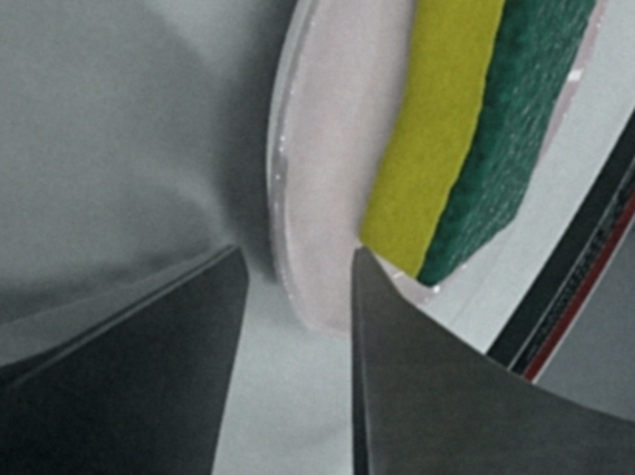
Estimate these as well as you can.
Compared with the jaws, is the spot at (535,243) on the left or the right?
Right

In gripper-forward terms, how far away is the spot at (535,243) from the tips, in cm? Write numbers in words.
Twenty centimetres

